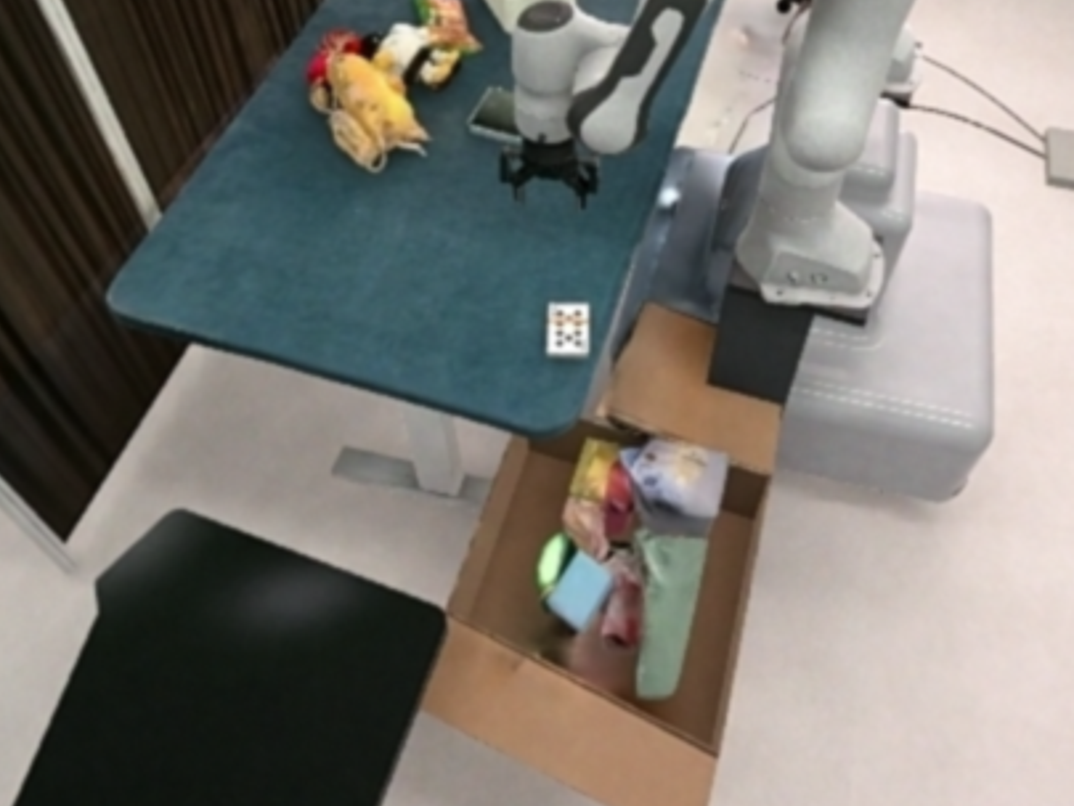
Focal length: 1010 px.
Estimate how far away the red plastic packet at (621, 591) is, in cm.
154.5
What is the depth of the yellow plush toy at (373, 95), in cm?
163.1
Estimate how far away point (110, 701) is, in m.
1.358
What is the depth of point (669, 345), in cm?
177.6
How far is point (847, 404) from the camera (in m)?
1.823
